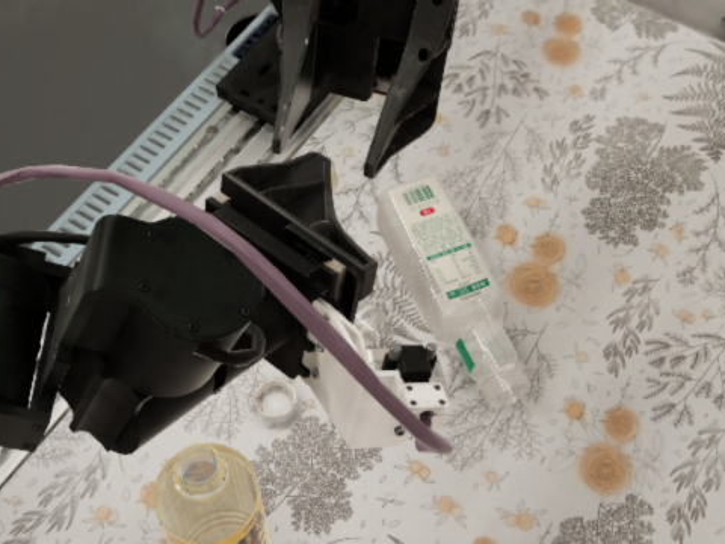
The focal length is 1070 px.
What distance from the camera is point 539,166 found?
991 millimetres

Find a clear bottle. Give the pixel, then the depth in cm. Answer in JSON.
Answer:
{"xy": [456, 271], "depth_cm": 86.1}

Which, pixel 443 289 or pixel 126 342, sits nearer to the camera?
pixel 126 342

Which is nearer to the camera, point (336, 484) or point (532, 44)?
point (336, 484)

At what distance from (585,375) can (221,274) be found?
1.650 feet

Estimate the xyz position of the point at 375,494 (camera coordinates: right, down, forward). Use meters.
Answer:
(0.010, 0.170, 0.813)

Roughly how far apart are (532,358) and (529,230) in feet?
0.43

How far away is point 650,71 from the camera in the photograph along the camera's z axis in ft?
3.47

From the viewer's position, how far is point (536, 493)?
32.09 inches

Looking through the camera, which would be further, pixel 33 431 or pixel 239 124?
pixel 239 124

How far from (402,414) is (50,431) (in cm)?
51.9

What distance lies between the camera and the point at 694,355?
0.88 metres

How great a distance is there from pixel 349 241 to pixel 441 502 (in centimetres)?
33.4

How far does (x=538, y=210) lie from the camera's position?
3.159ft

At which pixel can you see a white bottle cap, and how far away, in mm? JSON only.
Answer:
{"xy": [275, 401], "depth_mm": 855}

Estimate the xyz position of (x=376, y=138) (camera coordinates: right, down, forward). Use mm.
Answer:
(9, -81, 644)

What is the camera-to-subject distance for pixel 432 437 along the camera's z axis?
0.41m

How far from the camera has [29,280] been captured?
484mm

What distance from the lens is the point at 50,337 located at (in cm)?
48.7
